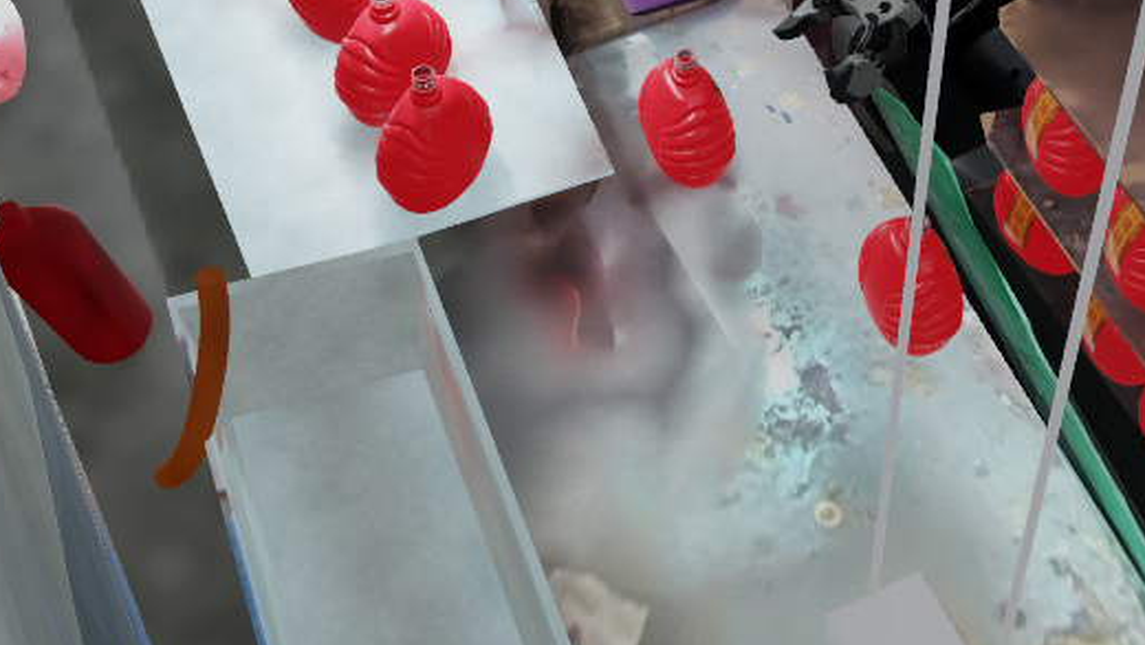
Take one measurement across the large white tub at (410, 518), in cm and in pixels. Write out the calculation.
Actual span ≈ 24.2 cm
Edge pixels: (242, 581), (508, 480)
Span in pixels = √((508 - 242)² + (581 - 480)²) = 285 px
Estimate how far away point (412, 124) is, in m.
2.021
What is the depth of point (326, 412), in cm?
208.3
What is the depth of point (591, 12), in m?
2.402
